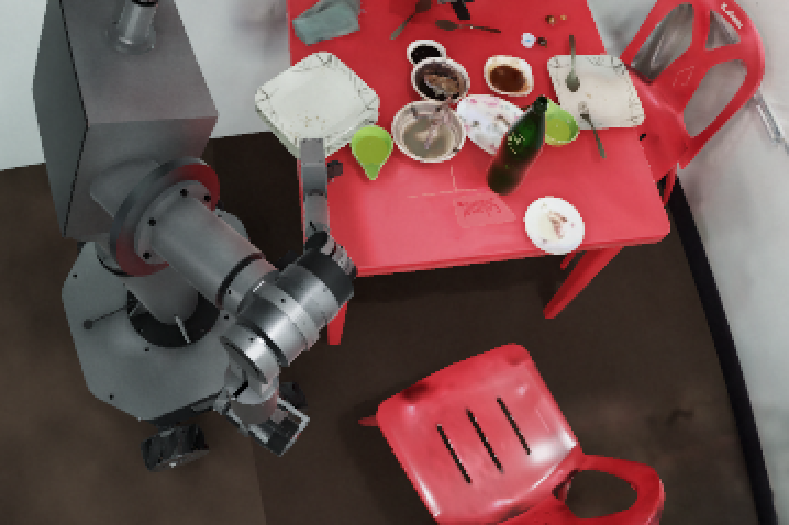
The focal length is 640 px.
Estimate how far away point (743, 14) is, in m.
1.495
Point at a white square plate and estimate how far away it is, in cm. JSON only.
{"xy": [317, 93], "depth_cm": 133.6}
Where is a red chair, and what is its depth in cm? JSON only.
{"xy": [480, 387], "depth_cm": 144.3}
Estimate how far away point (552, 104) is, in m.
1.358
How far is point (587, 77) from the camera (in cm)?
144.6
